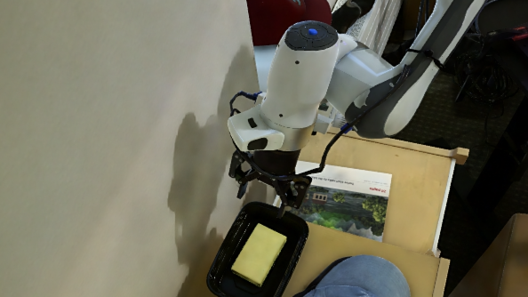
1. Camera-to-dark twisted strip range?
around 1.355m
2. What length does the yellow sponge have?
around 0.117m
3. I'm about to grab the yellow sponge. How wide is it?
around 0.068m
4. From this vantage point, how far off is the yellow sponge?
around 0.969m
